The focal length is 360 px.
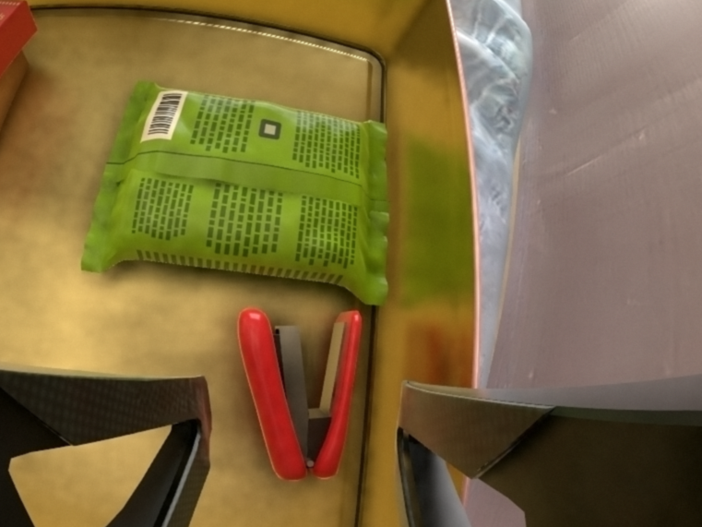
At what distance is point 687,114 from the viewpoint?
11.5 centimetres

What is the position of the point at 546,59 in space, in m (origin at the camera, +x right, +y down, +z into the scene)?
(0.173, -0.178, 0.253)

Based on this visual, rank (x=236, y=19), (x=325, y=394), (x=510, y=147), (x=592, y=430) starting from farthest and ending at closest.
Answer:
(x=510, y=147) → (x=236, y=19) → (x=325, y=394) → (x=592, y=430)

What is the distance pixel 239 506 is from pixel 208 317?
7.9 cm

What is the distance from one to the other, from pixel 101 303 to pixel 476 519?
0.208 meters

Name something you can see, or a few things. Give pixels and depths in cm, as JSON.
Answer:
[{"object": "green snack packet", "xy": [195, 153], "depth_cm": 11.8}, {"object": "red small stapler", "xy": [321, 430], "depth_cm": 11.9}]

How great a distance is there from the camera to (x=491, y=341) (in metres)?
0.191

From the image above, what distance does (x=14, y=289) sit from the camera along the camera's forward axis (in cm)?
10.5

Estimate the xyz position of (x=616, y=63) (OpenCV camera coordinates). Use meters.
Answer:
(0.176, -0.131, 0.170)

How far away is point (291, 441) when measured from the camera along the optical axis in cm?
11.3

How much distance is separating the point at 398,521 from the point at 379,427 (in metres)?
0.040

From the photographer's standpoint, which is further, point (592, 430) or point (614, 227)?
point (614, 227)

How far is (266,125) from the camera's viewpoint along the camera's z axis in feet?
0.427

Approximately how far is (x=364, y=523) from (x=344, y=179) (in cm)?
14.5

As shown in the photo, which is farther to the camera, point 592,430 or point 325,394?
point 325,394

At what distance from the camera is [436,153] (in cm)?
12.7

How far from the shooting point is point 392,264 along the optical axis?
151 millimetres

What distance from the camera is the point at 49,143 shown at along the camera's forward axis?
4.74 inches
